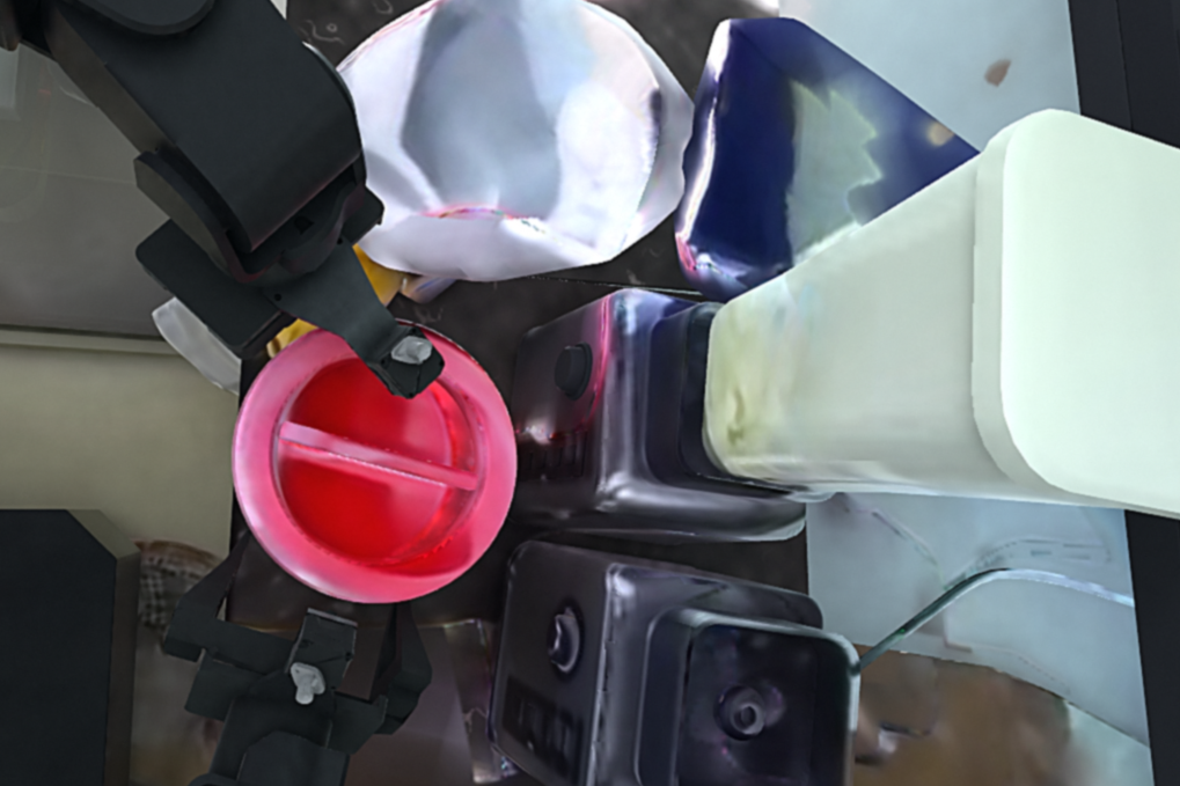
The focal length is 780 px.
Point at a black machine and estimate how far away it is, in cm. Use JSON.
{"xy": [691, 706], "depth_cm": 50.8}
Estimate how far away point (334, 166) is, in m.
0.29
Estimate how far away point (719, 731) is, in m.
0.51
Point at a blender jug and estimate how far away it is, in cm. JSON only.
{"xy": [1013, 333], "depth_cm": 27.3}
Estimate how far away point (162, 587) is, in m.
1.20
